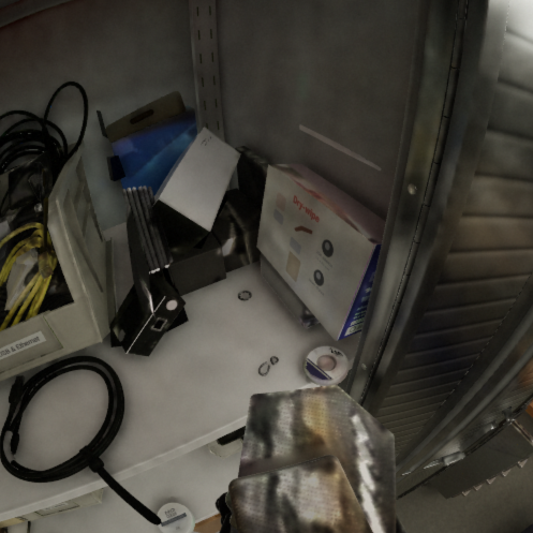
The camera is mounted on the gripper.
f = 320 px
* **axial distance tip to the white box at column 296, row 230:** 14.0 cm
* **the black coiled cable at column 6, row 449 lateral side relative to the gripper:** left
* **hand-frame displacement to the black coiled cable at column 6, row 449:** 27.8 cm left, 2.7 cm down and 6.4 cm forward
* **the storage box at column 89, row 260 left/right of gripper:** left
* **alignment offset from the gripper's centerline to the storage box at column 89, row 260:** 24.1 cm left and 17.1 cm up
